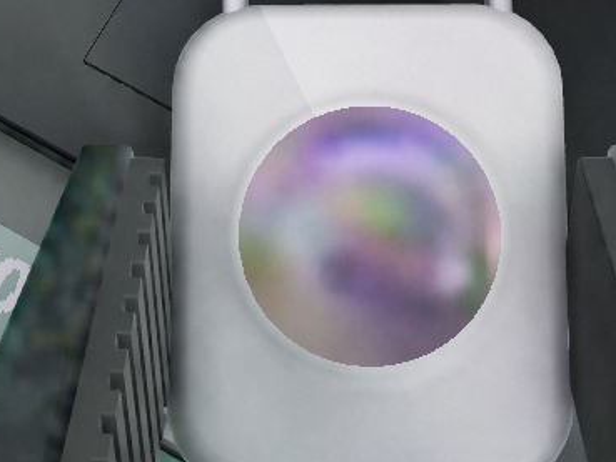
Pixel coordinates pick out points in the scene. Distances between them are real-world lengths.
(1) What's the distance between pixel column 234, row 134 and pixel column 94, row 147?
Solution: 0.5 in.
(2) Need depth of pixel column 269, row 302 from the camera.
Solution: 4.5 in.
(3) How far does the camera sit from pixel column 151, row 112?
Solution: 5.7 in.
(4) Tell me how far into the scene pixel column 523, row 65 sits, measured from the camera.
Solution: 4.7 in.
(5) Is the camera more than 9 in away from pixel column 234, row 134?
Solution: No.
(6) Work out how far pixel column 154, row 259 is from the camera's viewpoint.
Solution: 4.2 in.
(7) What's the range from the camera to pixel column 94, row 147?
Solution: 4.4 in.
